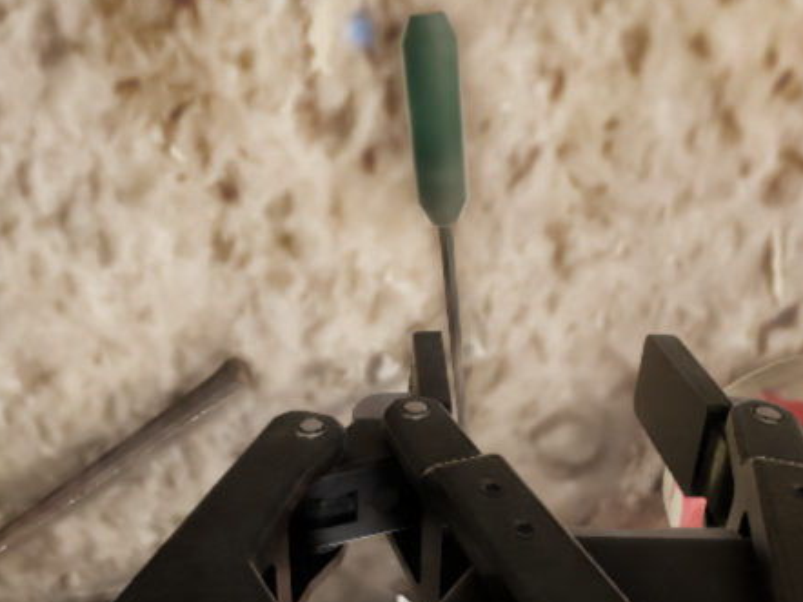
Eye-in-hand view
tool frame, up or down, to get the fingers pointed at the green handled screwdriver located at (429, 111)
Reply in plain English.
In the gripper frame, pointing straight at the green handled screwdriver located at (429, 111) requires the gripper to move up.
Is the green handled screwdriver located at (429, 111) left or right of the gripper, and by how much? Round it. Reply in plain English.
The sideways correction needed to align the end effector with the green handled screwdriver located at (429, 111) is 2 cm left.
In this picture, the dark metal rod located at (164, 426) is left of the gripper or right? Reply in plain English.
Relative to my fingers, the dark metal rod located at (164, 426) is on my left.
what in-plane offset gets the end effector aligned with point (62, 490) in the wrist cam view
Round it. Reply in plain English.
In the plane perpendicular to the gripper's axis, the tool must move to align with point (62, 490) by 25 cm left and 19 cm down.
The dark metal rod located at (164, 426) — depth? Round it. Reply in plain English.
From the look of it, the dark metal rod located at (164, 426) is 40 cm from the camera.
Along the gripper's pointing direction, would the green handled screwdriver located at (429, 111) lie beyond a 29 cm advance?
no
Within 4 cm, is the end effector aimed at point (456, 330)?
no
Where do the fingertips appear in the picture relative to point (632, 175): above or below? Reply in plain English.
The fingertips appear below point (632, 175) in the picture.
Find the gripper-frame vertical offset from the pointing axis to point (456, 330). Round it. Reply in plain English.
In the gripper's own frame, the vertical correction needed to align with point (456, 330) is 7 cm down.
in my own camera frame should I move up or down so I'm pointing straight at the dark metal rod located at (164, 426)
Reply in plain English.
The gripper, to aim squarely at the dark metal rod located at (164, 426), must move in the image down.
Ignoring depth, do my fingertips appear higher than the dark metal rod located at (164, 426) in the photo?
Yes.
